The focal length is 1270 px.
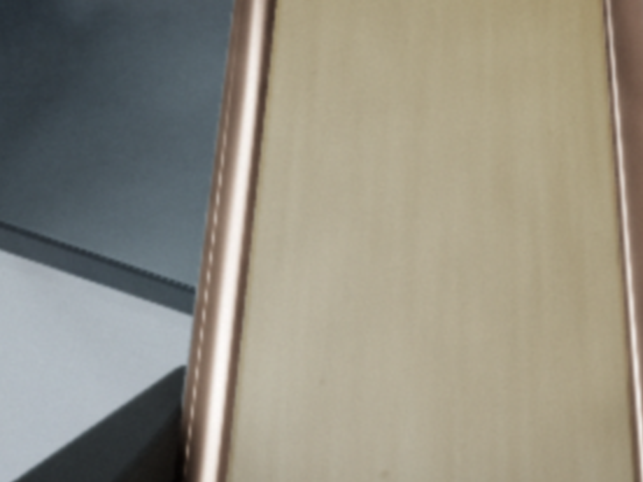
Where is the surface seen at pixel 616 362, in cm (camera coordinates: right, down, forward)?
(2.0, 0.8, 8.3)

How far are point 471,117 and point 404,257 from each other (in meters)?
0.013

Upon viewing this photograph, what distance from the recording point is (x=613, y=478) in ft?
0.256

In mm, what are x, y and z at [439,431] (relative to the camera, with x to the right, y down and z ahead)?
(8, 12, 82)

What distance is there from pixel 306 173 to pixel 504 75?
1.7 cm

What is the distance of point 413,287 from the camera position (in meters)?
0.088

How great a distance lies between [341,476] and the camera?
8.1 cm

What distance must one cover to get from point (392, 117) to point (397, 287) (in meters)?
0.015

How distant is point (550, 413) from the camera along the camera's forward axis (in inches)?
3.20

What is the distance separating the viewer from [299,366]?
0.085m

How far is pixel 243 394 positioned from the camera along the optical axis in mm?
85

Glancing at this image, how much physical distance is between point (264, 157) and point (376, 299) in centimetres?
1.5

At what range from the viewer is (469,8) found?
0.335 feet

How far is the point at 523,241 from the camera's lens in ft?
0.292

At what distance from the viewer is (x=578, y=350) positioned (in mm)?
84

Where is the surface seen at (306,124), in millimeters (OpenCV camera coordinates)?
(-1, -9, 97)

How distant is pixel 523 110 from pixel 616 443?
0.028 m
